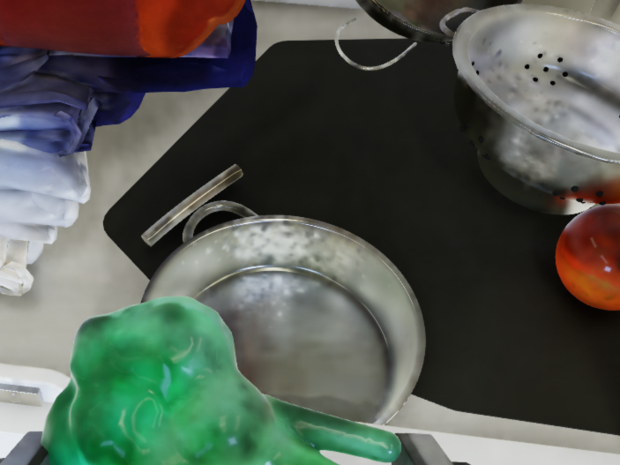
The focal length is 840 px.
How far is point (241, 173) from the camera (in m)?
0.322
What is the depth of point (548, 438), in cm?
28.0
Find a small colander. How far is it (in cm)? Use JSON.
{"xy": [619, 126], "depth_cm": 34.4}
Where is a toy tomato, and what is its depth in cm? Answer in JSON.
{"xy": [595, 259], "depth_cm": 29.1}
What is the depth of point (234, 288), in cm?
31.6
